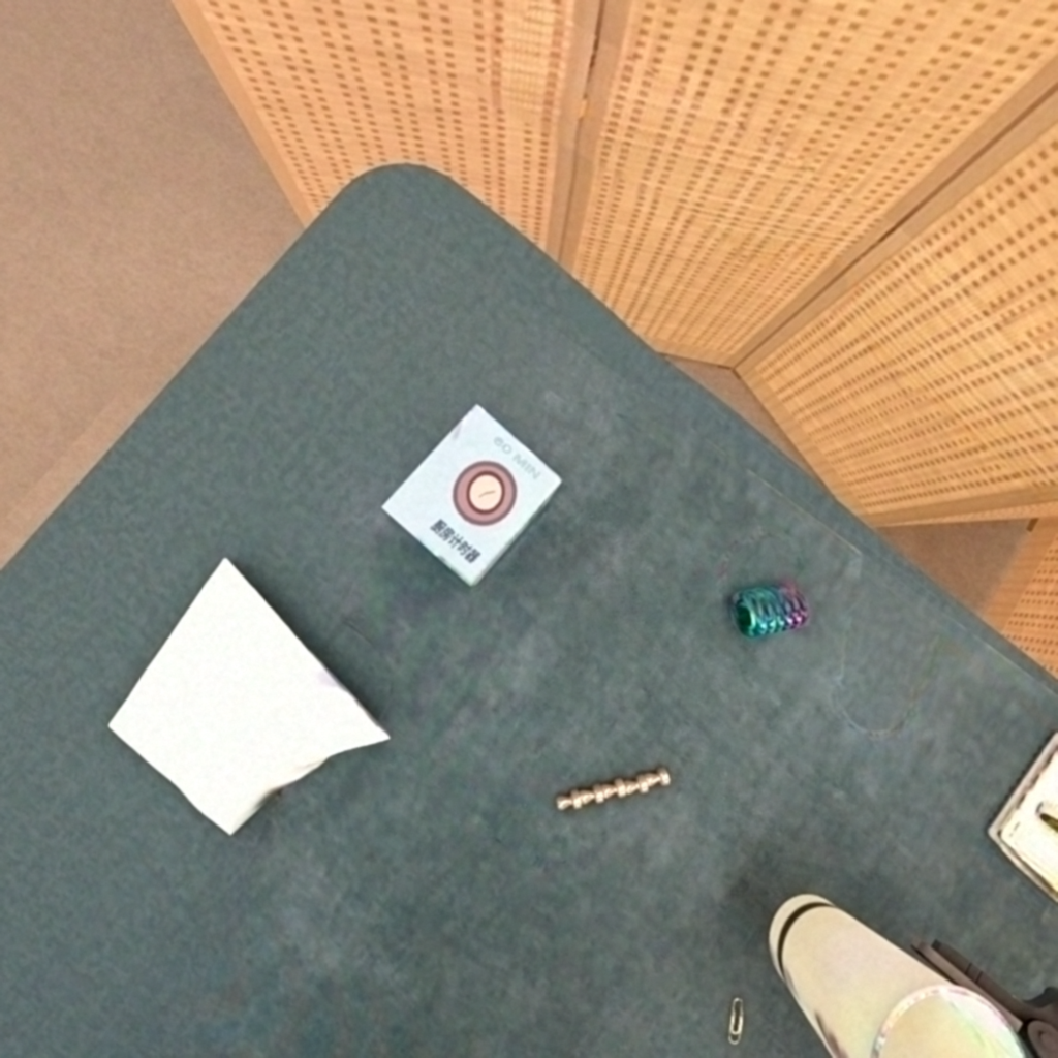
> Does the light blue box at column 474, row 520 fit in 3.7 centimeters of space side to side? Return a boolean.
False
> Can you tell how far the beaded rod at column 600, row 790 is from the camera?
Approx. 31.8 centimeters.
